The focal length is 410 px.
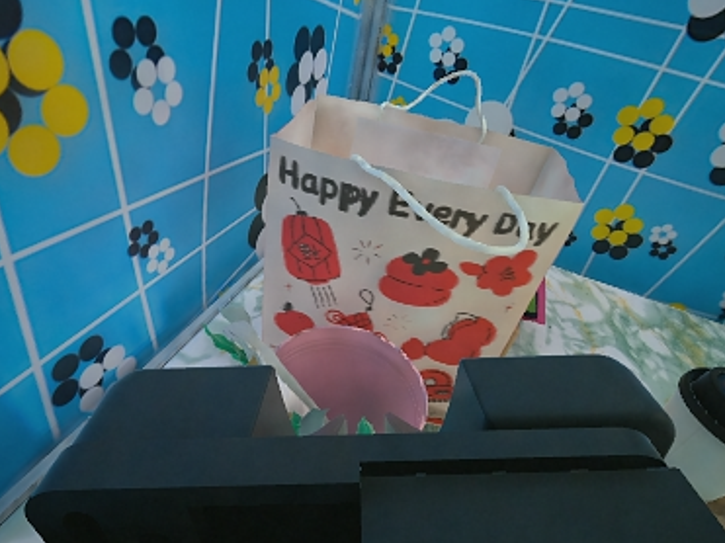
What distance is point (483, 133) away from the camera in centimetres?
35.2

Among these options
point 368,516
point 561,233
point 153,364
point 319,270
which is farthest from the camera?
point 153,364

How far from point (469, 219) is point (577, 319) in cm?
43.9

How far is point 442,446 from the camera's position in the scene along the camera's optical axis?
0.039 m

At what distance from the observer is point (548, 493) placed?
36 mm

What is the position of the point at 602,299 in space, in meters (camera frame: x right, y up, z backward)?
(0.386, -0.045, -0.674)

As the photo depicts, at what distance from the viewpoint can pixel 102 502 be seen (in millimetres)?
37

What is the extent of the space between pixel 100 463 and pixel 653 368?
68.1cm

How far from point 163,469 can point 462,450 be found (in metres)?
0.028

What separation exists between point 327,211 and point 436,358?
0.555 feet

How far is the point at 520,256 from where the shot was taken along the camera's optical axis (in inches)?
11.29

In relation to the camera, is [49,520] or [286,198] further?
[286,198]

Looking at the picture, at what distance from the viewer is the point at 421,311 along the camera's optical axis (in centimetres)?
33.1

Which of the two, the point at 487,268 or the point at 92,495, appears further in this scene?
the point at 487,268

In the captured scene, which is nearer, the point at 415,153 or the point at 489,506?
the point at 489,506

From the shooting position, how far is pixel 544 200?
260 millimetres

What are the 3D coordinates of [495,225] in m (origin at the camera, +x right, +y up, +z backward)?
(0.087, 0.030, -0.272)

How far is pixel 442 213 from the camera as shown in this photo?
271 mm

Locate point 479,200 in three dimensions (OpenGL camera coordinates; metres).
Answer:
(0.073, 0.045, -0.260)

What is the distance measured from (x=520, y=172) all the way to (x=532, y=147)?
0.023 m

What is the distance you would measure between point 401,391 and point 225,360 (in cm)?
22.7

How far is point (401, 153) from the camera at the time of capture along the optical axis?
0.378 meters

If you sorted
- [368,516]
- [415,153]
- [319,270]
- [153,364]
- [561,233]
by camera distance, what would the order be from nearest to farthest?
1. [368,516]
2. [561,233]
3. [319,270]
4. [415,153]
5. [153,364]
